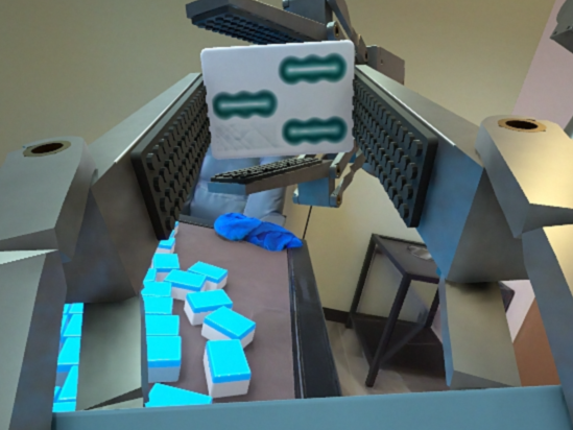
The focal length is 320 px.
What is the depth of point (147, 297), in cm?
38.4
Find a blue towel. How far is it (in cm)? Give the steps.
Pixel: (271, 237)
Opposite edges: (216, 221), (301, 245)
Apparent size = sqrt((301 - 216)^2 + (245 - 221)^2) = 88 px
Real size ≈ 19.5 cm
Distance = focal length * real size / apparent size = 320 * 19.5 / 88 = 70.9 cm
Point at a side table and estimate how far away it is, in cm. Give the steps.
Pixel: (419, 347)
Opposite edges: (389, 236), (398, 379)
Apparent size = sqrt((398 - 389)^2 + (379 - 236)^2) = 143 px
Real size ≈ 67.0 cm
Distance = focal length * real size / apparent size = 320 * 67.0 / 143 = 149.9 cm
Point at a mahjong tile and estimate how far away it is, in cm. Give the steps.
Pixel: (224, 318)
Opposite edges: (203, 319), (254, 332)
Apparent size = sqrt((254 - 203)^2 + (332 - 319)^2) = 53 px
Real size ≈ 6.1 cm
Distance = focal length * real size / apparent size = 320 * 6.1 / 53 = 36.8 cm
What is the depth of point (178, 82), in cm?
10.4
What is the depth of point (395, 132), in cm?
7.1
